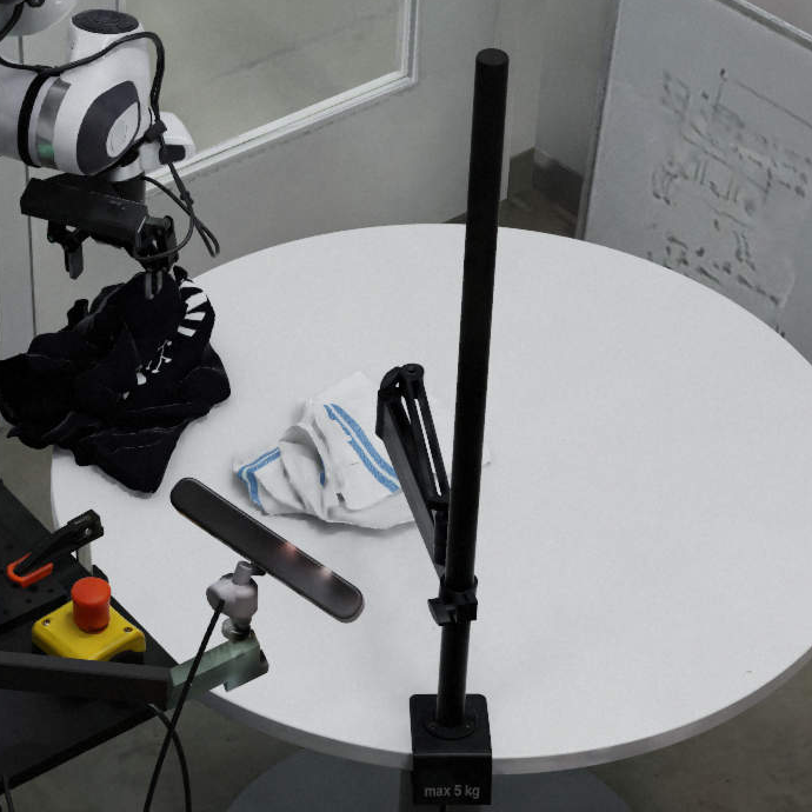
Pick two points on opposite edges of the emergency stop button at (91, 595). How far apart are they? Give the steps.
True span ≈ 5.0 cm
Endpoints: (91, 576), (91, 630)
Span in the image = 630 − 576 = 54 px
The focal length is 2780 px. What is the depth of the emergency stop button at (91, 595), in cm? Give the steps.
Depth = focal length × true span ÷ span in the image = 2780 × 5.0 ÷ 54 = 257.4 cm
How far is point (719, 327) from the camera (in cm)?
326.3
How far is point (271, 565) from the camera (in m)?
2.271
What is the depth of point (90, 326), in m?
3.061
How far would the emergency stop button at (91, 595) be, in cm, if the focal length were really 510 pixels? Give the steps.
Depth = focal length × true span ÷ span in the image = 510 × 5.0 ÷ 54 = 47.2 cm
